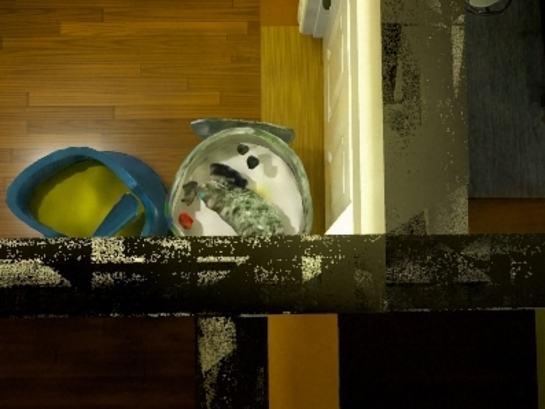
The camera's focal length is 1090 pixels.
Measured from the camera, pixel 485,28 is 3.95 m away.
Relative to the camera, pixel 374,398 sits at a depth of 3.82 m.
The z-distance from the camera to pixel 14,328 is 3.83 m.
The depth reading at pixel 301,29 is 3.90 m.
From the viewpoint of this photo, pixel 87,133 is 3.90 m away.
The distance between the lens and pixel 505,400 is 3.82 m.
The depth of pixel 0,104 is 3.90 m.
